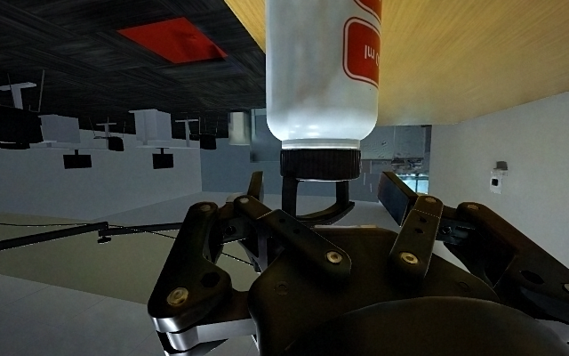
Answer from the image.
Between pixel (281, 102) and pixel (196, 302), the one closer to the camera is pixel (196, 302).
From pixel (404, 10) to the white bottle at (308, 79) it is 32 cm.
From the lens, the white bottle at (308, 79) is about 14 cm away.
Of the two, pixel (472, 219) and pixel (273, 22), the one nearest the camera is pixel (472, 219).
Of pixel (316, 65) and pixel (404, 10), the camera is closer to pixel (316, 65).
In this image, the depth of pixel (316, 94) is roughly 14 cm.
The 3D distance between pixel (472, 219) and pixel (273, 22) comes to 17 cm.
